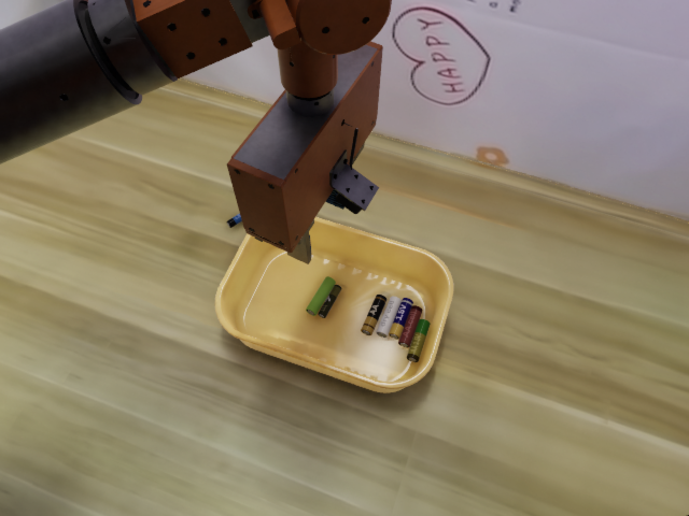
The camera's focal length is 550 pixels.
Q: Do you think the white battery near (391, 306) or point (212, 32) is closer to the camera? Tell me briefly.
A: Closer: point (212, 32)
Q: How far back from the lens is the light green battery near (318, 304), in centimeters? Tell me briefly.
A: Close to 65.1 cm.
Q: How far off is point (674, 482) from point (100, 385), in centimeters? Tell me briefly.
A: My estimate is 61.8 cm.
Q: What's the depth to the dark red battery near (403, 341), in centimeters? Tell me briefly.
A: Roughly 62.8 cm.
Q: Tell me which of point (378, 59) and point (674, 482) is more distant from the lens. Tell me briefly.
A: Point (674, 482) is farther.
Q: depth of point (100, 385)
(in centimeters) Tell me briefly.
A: It's 61.5 cm away.
